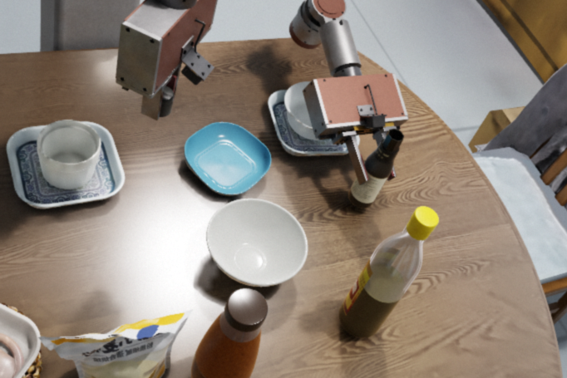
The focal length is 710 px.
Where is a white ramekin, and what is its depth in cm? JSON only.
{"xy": [67, 149], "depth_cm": 105.9}
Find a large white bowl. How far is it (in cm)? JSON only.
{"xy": [270, 254], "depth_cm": 104.4}
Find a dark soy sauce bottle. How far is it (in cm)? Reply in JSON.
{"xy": [366, 194], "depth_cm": 111.9}
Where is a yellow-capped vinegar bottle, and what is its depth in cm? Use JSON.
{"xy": [387, 285], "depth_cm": 90.6}
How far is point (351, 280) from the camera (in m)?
1.069
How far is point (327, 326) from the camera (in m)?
1.005
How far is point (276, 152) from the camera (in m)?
1.198
